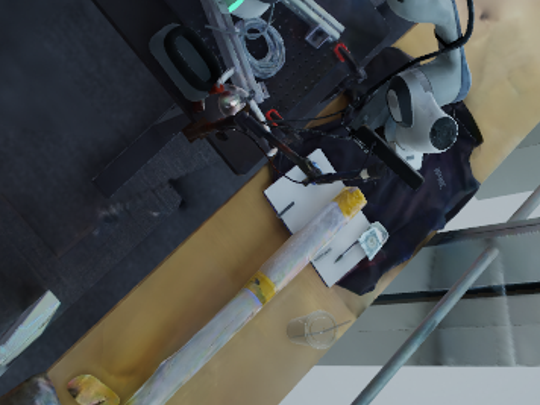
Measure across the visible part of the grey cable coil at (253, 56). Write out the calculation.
Actual size ≈ 14.3 cm
Edges: (241, 19), (260, 77)
Apparent size = √((260 − 241)² + (77 − 19)²) = 61 px
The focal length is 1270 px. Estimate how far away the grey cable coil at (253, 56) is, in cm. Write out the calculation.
Depth = focal length × actual size ÷ apparent size = 1270 × 14.3 ÷ 61 = 297.7 cm
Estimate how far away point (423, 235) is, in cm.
339.0
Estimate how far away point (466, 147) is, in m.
3.481
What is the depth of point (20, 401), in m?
2.784
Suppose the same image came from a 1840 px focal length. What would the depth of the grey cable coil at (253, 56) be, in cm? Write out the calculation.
Depth = focal length × actual size ÷ apparent size = 1840 × 14.3 ÷ 61 = 431.3 cm
